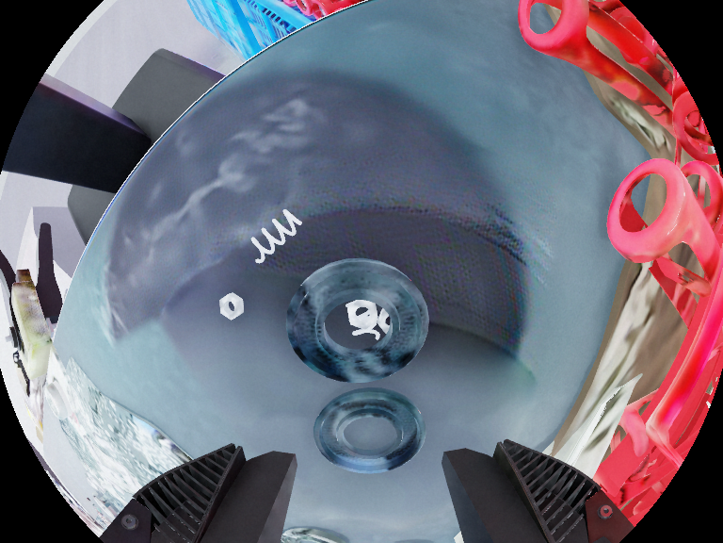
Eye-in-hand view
1. distance from the small white coil spring near <255, 242> to point <99, 182>? Answer in a sentence.
Between the small white coil spring near <255, 242> and point <99, 182>, the distance is 57.2 cm.
2. Depth reading at the small white coil spring near <255, 242>? Answer in a sentence.
From where the picture was taken, the small white coil spring near <255, 242> is about 8.4 cm away.
3. Let me know the depth of point <360, 326>. Answer in a sentence.
Point <360, 326> sits 8.1 cm from the camera.
4. in the picture how much farther away point <99, 182> is than point <162, 452>
Answer in a sentence.
Point <99, 182> is more remote from the camera than point <162, 452> by 20.8 cm.
5. From this vantage point, how far off is the blue-grey ring near <410, 433>? Answer in a sentence.
The distance from the camera to the blue-grey ring near <410, 433> is 9.5 cm.
6. At what distance from the camera does point <450, 470> appear? Answer in a sentence.
Point <450, 470> has a depth from the camera of 6.8 cm.
